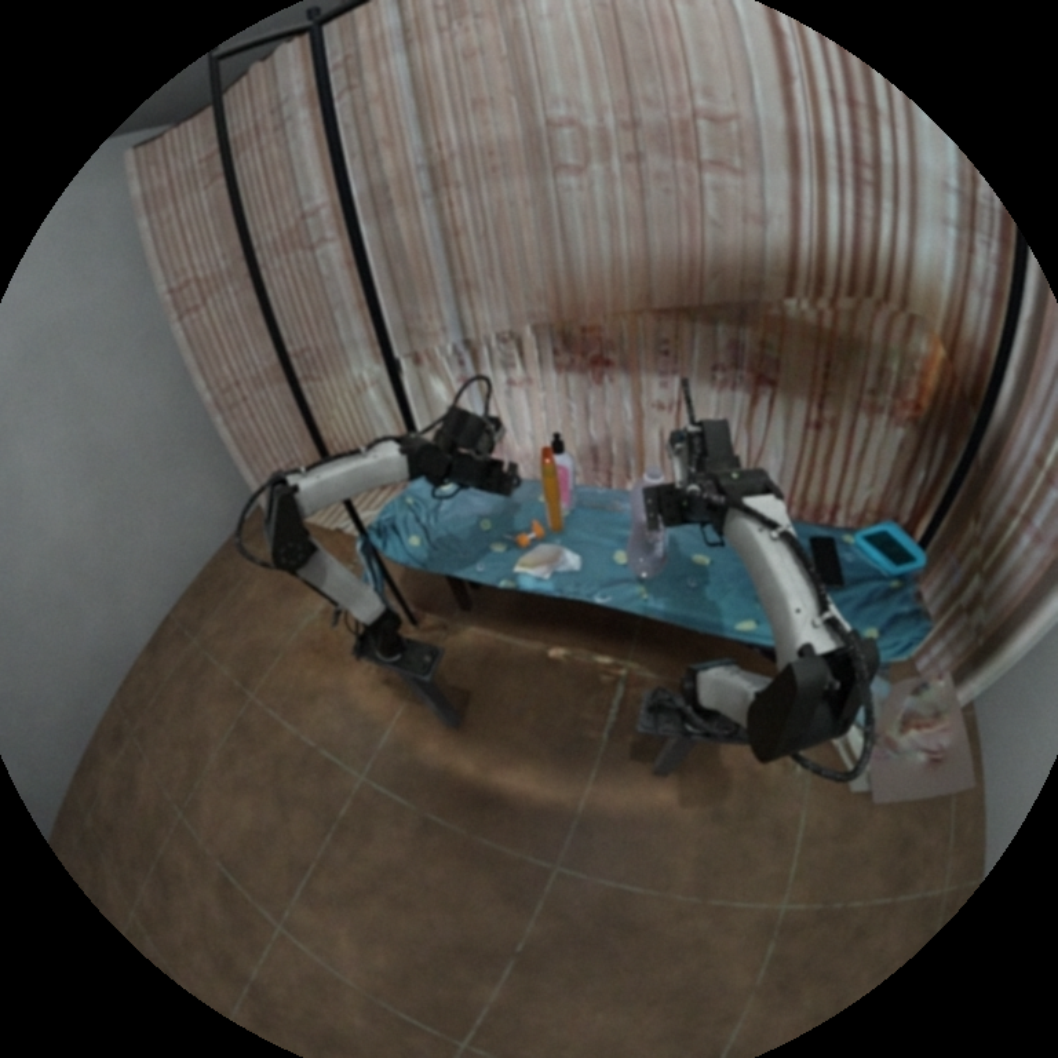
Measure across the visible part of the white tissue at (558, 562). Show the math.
Actual size: about 14.8 cm
Endpoints: (520, 557), (581, 565)
Size in the image = sqrt((581 - 520)^2 + (565 - 557)^2) = 62 px
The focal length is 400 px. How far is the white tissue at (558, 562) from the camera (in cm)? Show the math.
Depth = focal length * actual size / size in the image = 400 * 14.8 / 62 = 95.5 cm
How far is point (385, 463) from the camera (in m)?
0.558
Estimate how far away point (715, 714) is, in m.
0.536
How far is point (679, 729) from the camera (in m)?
0.581
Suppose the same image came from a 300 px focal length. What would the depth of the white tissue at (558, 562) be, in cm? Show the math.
Depth = focal length * actual size / size in the image = 300 * 14.8 / 62 = 71.6 cm
